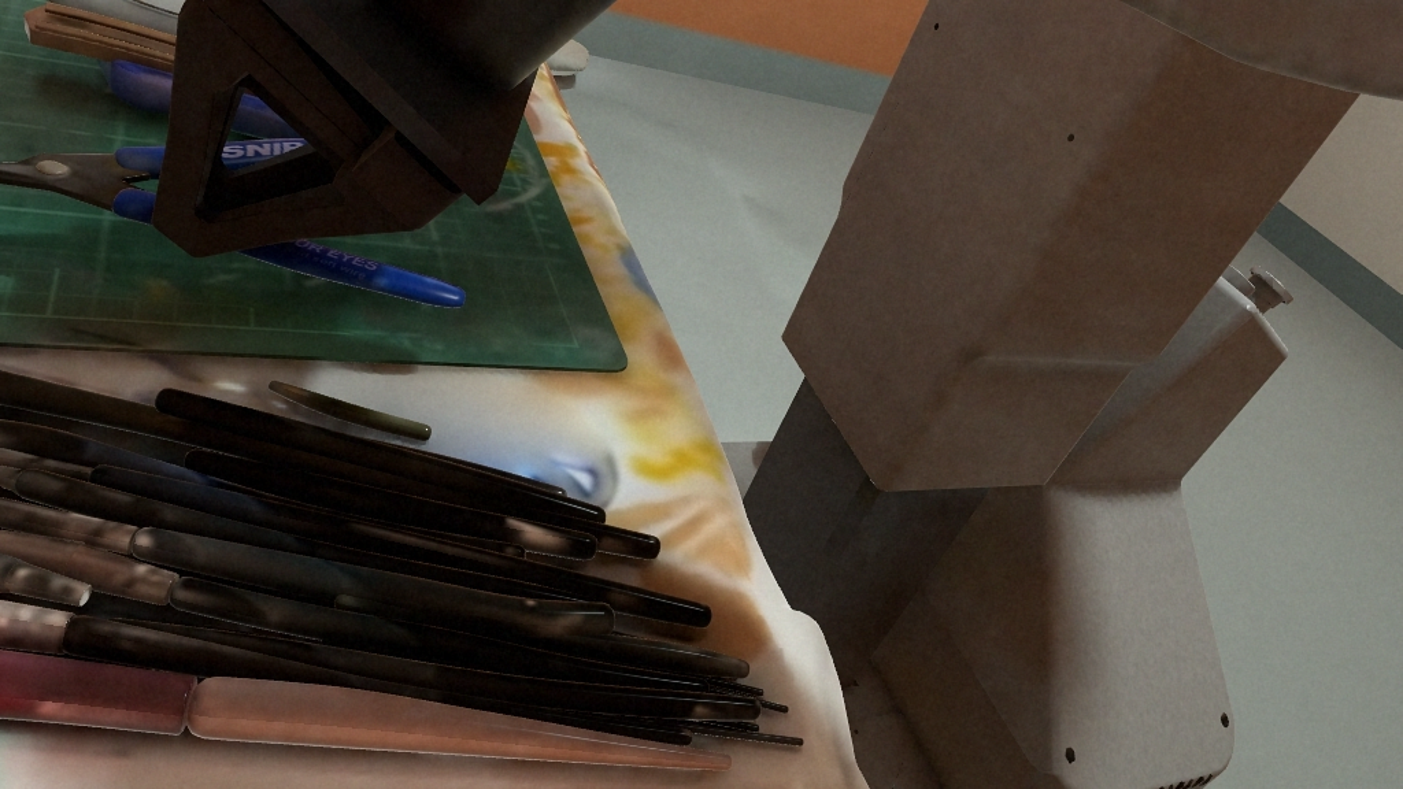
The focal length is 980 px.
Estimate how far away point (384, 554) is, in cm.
23.7
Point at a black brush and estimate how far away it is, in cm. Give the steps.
Position in the image: (333, 449)
Opposite edges: (156, 398), (606, 515)
Size in pixels = sqrt((606 - 156)^2 + (515 - 398)^2) = 465 px
True size ≈ 11.5 cm
Distance = focal length * true size / size in pixels = 980 * 11.5 / 465 = 24.2 cm
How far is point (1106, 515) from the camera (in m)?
0.812
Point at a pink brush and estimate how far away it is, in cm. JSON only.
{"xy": [407, 725], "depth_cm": 20.2}
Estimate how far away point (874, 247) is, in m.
0.641
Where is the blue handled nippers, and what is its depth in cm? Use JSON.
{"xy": [71, 176], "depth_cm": 26.6}
